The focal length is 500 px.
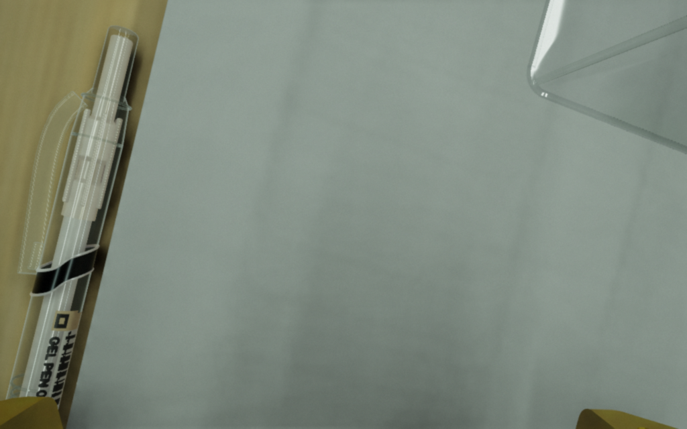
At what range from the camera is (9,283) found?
0.115m

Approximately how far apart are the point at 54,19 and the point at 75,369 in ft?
0.270

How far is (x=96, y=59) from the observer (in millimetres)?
118

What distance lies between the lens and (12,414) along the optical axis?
0.079 meters

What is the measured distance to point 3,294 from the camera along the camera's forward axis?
0.114m

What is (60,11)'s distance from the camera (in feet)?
0.380

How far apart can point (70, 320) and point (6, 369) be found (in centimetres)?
2.2

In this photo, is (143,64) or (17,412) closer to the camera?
(17,412)

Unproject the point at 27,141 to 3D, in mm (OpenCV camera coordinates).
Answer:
(-73, -17, 115)

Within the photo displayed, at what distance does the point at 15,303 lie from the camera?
11.5 centimetres

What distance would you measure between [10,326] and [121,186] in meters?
0.041

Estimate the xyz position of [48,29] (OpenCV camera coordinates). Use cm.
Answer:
(-6.8, -4.3, 11.5)

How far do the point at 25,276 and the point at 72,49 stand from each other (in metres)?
0.054

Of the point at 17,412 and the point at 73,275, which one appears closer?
the point at 17,412

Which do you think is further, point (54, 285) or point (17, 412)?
point (54, 285)

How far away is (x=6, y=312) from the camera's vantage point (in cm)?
11.5

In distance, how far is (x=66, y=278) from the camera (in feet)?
0.354
